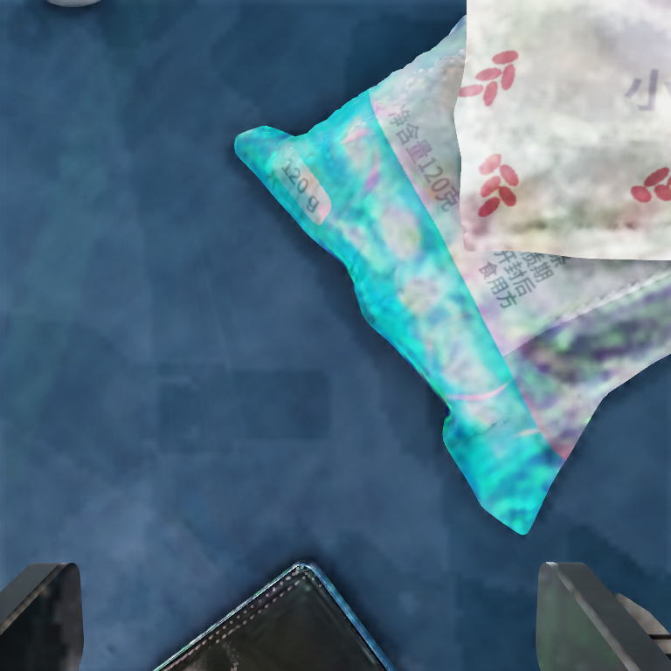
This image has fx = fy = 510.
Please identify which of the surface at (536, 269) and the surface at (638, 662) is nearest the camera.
The surface at (638, 662)

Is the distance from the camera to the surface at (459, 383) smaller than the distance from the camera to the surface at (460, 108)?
No

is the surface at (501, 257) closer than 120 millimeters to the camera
No

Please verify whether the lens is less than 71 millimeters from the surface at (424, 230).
No

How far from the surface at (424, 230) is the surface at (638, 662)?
120 millimeters

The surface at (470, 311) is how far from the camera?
159 millimeters

